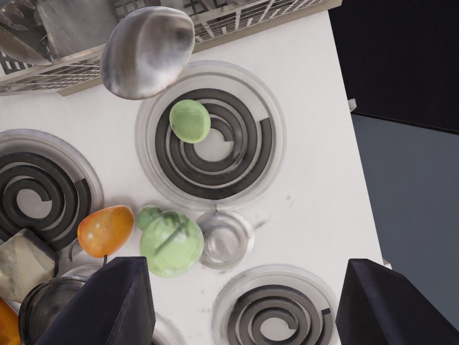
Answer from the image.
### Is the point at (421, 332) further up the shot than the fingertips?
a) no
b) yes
a)

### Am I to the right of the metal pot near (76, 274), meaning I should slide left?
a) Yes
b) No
a)

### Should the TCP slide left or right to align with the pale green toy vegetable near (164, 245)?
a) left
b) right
a)

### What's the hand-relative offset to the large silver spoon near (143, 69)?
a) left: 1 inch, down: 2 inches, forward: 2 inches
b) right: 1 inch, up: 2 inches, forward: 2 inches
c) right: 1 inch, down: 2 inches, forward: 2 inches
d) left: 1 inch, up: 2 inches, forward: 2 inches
d)

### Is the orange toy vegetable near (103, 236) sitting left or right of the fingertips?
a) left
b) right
a)

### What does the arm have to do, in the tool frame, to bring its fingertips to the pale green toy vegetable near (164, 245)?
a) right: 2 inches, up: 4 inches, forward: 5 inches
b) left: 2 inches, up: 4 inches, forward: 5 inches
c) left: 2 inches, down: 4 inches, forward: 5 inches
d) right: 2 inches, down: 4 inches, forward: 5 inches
c)

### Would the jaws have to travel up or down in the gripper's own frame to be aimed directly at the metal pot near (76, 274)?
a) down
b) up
a)

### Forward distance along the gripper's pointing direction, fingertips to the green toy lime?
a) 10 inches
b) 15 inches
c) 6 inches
c)

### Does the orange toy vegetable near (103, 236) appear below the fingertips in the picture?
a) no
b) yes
a)

